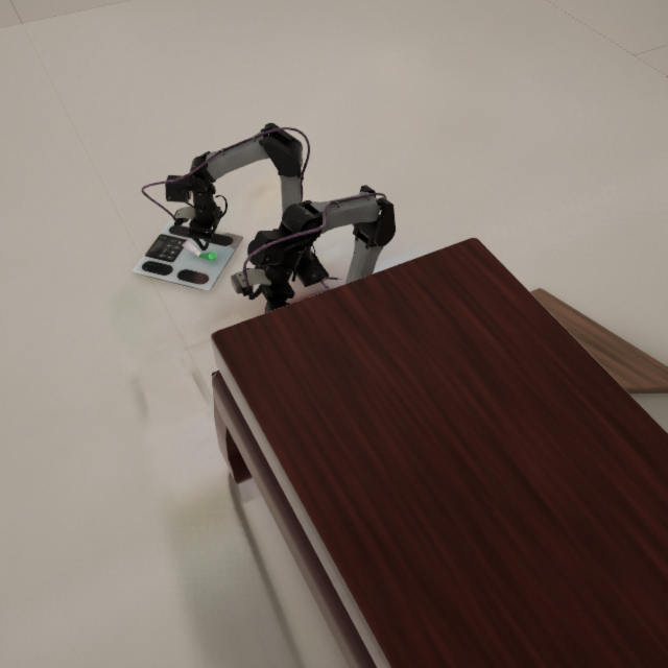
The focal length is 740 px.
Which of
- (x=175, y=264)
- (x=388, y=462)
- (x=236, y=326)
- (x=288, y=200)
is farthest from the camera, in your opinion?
(x=175, y=264)

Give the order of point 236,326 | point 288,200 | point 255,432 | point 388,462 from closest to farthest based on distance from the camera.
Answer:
point 388,462
point 255,432
point 236,326
point 288,200

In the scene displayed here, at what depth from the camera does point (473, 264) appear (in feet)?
5.193

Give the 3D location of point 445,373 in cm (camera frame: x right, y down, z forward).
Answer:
(20.8, 7.3, 138.6)

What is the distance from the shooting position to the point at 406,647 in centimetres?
105.5

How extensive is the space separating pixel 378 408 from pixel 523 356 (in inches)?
12.06

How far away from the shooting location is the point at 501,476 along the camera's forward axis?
4.068 ft

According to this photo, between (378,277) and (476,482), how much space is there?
51.1 cm

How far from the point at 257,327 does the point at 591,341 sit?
1.049 m

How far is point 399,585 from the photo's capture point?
1.116 meters

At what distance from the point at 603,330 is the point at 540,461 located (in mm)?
950

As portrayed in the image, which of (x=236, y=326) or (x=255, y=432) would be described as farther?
(x=236, y=326)

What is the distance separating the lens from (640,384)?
1.958 meters

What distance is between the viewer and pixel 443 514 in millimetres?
1194

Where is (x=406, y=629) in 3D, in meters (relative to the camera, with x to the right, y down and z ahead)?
(0.105, 0.427, 1.072)

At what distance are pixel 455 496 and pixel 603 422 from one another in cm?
31.4

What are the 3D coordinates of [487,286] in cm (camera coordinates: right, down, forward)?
(31.9, -9.8, 153.9)

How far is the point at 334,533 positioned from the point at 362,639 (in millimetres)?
163

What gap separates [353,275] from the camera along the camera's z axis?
1873mm

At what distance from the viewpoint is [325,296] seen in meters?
1.519

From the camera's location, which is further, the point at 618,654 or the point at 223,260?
the point at 223,260

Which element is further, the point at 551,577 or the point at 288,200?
the point at 288,200

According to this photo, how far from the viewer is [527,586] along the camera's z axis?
1.115m
